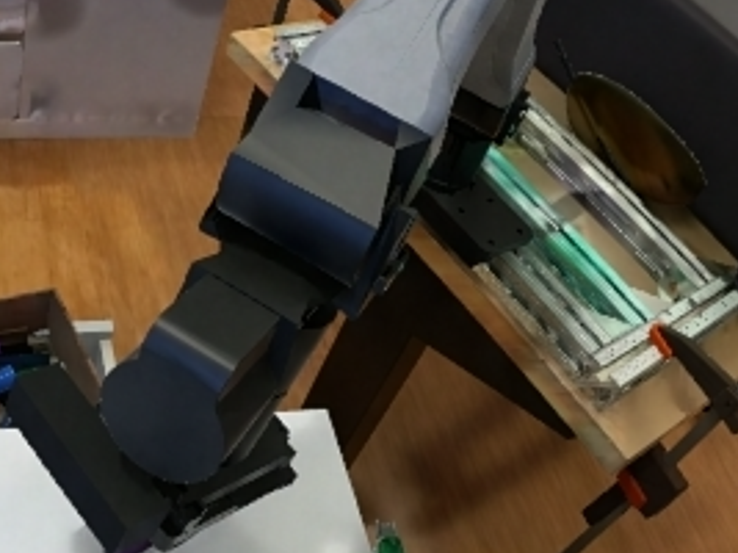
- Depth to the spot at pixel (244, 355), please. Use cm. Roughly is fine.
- Looks like 32 centimetres.
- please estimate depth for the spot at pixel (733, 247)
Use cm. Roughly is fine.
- I'd say 98 centimetres.
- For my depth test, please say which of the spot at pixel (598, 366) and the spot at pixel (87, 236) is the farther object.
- I'd go with the spot at pixel (87, 236).
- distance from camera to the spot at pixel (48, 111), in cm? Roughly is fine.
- Depth: 177 centimetres.
